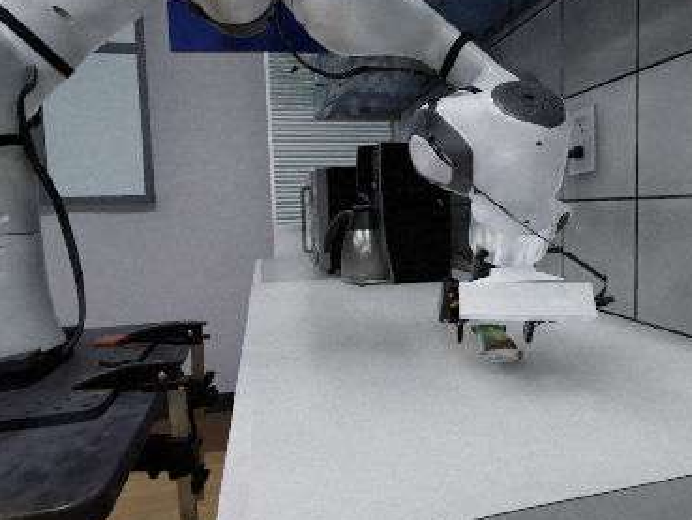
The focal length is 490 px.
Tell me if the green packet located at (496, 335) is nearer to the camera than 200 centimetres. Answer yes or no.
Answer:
Yes.
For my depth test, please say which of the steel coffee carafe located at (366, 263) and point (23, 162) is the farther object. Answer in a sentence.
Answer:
As for the steel coffee carafe located at (366, 263) and point (23, 162), the farther away is the steel coffee carafe located at (366, 263).
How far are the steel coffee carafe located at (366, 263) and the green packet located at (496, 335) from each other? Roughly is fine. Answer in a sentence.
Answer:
A straight line from the steel coffee carafe located at (366, 263) to the green packet located at (496, 335) would be 64 centimetres long.
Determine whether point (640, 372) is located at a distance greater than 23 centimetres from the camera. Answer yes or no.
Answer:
Yes.
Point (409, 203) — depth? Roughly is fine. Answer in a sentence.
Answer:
The camera depth at point (409, 203) is 124 centimetres.
